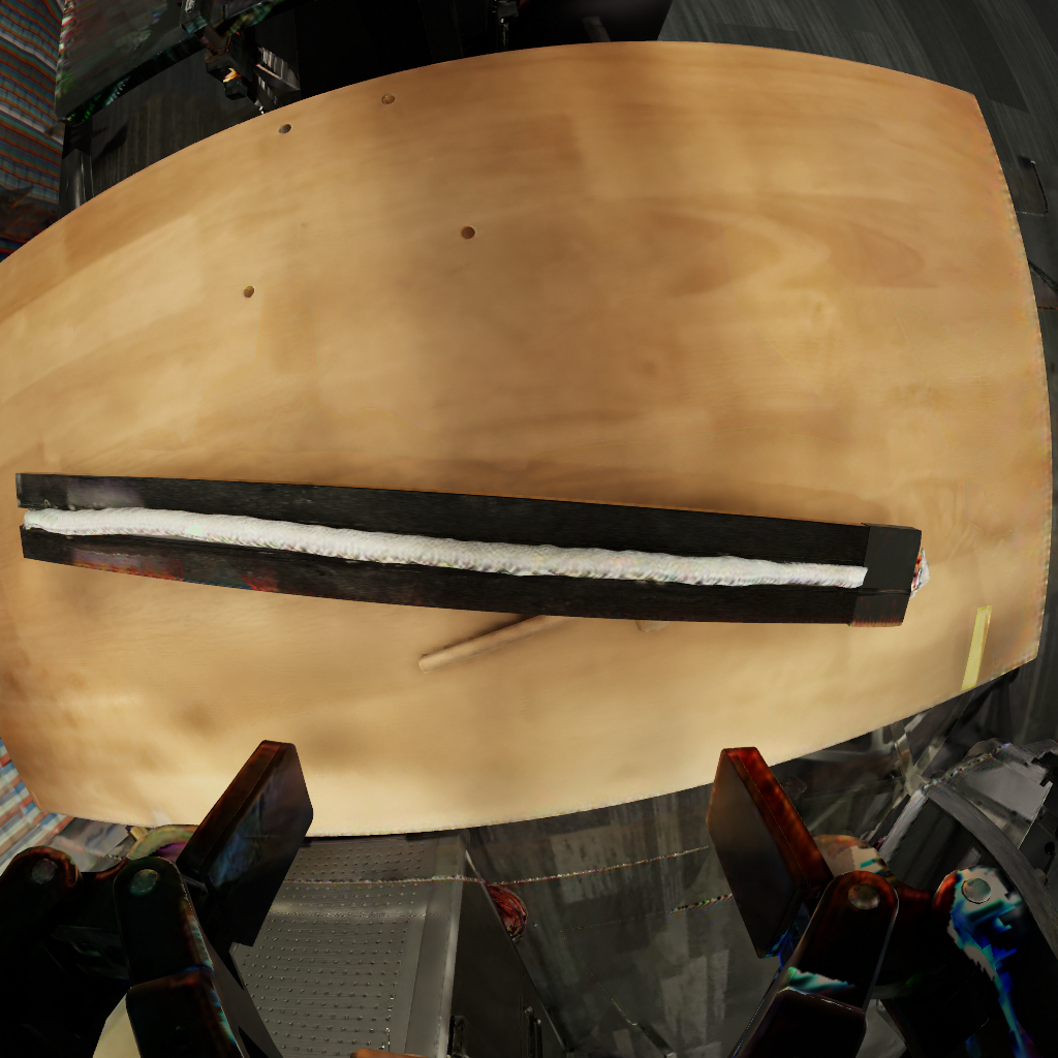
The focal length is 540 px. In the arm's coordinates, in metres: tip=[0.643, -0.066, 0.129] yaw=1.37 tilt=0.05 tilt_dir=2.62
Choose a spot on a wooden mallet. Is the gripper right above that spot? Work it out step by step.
Wooden mallet: at (519, 631)
Spot straight below the gripper: (515, 551)
Error right in the picture ≈ 0.001 m
Error up in the picture ≈ -0.067 m
Picture right, in the arm's axes = (cos(yaw), sin(yaw)) = (cos(1.37), sin(1.37)) = (0.199, 0.980)
Picture up, in the arm's axes = (-sin(yaw), cos(yaw)) = (-0.980, 0.199)
Move = error right × picture right + error up × picture up = 0.001 × (0.199, 0.980) + (-0.067) × (-0.980, 0.199) = (0.066, -0.012) m
Target = tip + move = (0.643, -0.066) + (0.066, -0.012) = (0.709, -0.078) m
Length of the move = √(0.066² + (-0.012)²) = 0.067 m
Lined up (within 0.02 m)? 0.067 ≥ 0.02, so no
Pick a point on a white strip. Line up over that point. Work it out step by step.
White strip: at (744, 574)
Spot straight below the gripper: (515, 551)
Error right in the picture ≈ 0.134 m
Error up in the picture ≈ -0.016 m
Picture right, in the arm's axes = (cos(yaw), sin(yaw)) = (cos(1.37), sin(1.37)) = (0.199, 0.980)
Picture up, in the arm's axes = (-sin(yaw), cos(yaw)) = (-0.980, 0.199)
Move = error right × picture right + error up × picture up = 0.134 × (0.199, 0.980) + (-0.016) × (-0.980, 0.199) = (0.042, 0.128) m
Target = tip + move = (0.643, -0.066) + (0.042, 0.128) = (0.685, 0.062) m
Length of the move = √(0.042² + 0.128²) = 0.135 m
Lined up already (within 0.02 m)? 0.135 ≥ 0.02, so no
